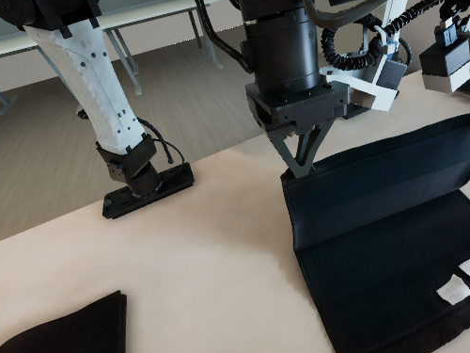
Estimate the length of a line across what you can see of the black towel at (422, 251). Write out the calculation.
Real size: about 25.5 cm
Opposite edges: (386, 138), (451, 340)
Size in the image = sqrt((451 - 386)^2 + (340 - 138)^2) = 212 px
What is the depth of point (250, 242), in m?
0.395
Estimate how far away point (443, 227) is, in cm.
35.2
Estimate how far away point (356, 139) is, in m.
0.548
